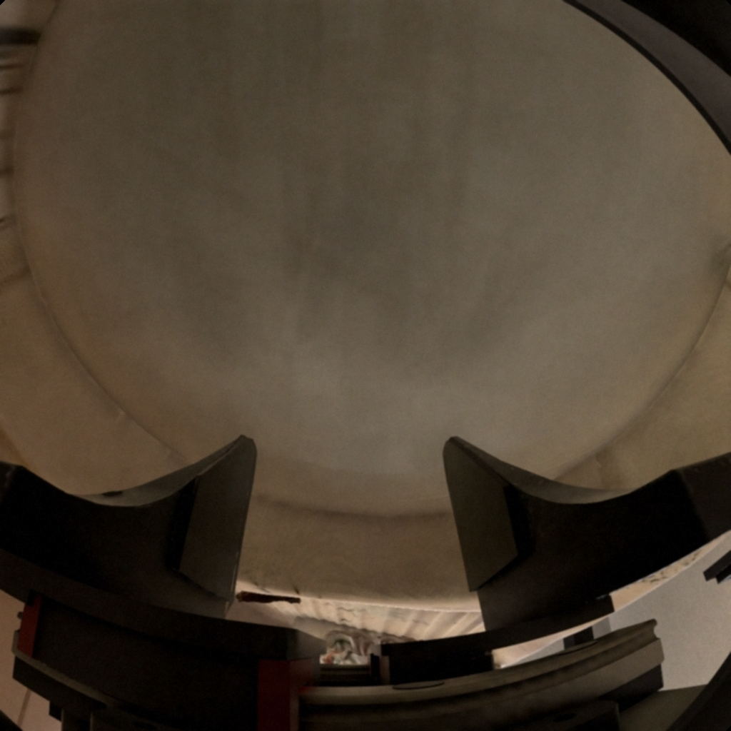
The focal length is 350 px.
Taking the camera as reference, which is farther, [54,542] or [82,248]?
[82,248]

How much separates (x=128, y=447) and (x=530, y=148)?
291 millimetres

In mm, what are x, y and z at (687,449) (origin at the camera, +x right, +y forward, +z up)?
(181, 136, -47)

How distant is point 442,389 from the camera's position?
172mm

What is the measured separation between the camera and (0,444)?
0.15m

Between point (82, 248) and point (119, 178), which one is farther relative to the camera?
point (82, 248)

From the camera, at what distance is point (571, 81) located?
0.280 feet

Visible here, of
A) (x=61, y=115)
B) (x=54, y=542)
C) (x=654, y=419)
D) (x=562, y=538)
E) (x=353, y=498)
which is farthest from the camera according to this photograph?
(x=353, y=498)

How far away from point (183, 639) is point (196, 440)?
223 mm

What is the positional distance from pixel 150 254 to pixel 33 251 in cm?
10.6

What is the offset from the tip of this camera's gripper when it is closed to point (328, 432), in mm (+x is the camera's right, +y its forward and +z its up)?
(-14, 58, -9)

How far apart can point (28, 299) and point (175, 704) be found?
0.26 meters

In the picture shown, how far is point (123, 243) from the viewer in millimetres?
141

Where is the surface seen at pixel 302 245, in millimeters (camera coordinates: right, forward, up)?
(-26, 137, 49)

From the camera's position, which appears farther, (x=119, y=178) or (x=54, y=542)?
(x=119, y=178)

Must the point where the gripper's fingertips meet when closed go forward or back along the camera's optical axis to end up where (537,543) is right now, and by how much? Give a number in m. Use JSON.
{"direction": "back", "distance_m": 0.070}

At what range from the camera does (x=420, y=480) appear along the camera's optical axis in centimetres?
21.5

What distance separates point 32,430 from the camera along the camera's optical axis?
0.16m

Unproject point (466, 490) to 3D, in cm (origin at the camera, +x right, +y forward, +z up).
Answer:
(3.6, 11.6, -4.4)

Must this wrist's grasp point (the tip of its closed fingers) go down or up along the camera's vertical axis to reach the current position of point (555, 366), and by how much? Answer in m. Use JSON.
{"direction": "up", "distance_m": 0.028}

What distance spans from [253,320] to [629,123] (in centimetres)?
18.8

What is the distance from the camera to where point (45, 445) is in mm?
165

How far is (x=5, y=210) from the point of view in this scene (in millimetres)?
120

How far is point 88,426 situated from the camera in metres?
0.19

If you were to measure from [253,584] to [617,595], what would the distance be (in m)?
0.30

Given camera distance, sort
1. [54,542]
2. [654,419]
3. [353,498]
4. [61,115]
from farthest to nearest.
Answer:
1. [353,498]
2. [654,419]
3. [61,115]
4. [54,542]

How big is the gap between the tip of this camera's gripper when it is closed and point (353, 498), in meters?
0.12
